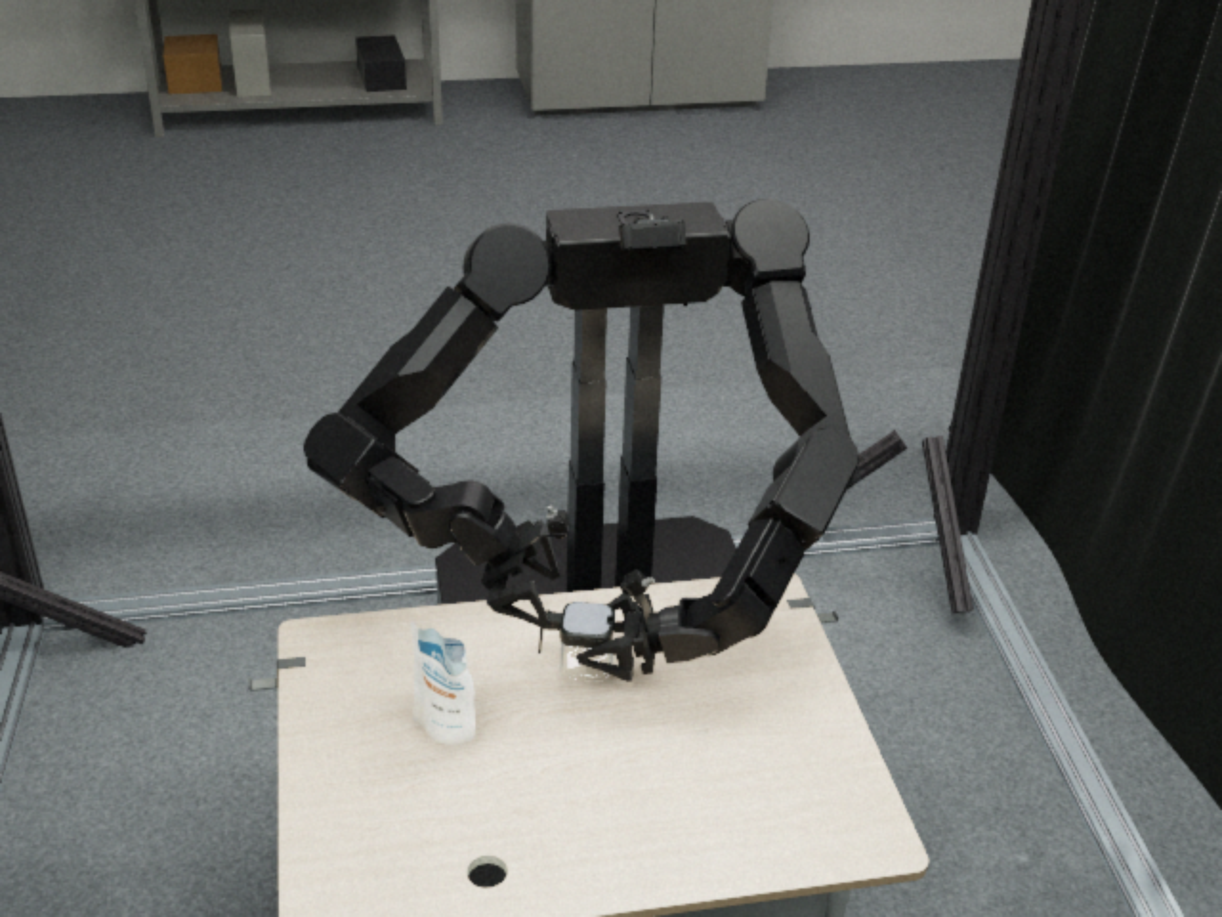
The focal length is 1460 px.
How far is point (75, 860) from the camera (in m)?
2.578
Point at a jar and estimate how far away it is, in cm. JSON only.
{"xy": [587, 633], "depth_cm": 200.9}
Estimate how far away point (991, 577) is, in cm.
327.2
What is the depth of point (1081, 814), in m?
2.727
